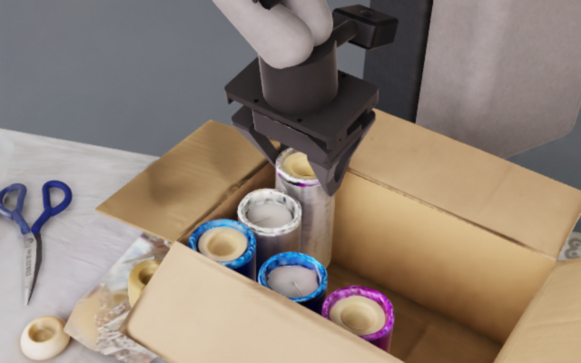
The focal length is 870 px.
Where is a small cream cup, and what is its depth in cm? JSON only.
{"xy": [41, 333], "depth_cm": 73.9}
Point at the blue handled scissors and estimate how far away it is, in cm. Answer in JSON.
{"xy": [30, 250], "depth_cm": 81.4}
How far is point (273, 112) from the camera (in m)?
0.64
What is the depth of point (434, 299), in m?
0.75
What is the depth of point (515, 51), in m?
0.81
